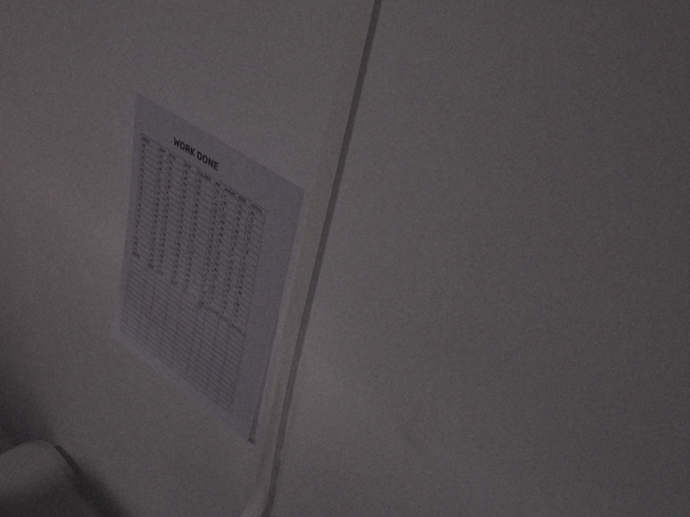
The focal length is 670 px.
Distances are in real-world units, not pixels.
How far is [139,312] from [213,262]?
205 millimetres

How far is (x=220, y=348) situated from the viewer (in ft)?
2.949

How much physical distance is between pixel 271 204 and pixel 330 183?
0.102 m

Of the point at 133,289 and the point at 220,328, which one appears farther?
the point at 133,289

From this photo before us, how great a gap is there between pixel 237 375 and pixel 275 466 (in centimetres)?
13.5

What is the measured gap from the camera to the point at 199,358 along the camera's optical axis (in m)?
0.933

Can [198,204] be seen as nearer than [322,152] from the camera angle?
No

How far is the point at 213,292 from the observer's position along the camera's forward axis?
0.874m

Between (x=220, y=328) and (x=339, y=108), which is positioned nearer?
(x=339, y=108)

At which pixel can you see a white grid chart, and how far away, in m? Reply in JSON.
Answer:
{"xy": [203, 200], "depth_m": 0.832}

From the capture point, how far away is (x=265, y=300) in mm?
814

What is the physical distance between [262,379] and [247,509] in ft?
0.733

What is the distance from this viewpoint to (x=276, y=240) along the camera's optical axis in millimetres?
770

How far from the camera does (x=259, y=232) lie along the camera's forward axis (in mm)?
784

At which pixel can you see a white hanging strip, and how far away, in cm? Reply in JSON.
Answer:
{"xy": [285, 369], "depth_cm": 81.8}

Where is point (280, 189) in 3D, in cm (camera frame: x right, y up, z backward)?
(-7.2, 7.6, -74.0)

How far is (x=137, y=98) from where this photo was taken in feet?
2.804

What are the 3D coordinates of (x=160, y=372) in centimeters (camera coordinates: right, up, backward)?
(-27.3, -16.9, -99.2)

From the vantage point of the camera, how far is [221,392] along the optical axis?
924 millimetres
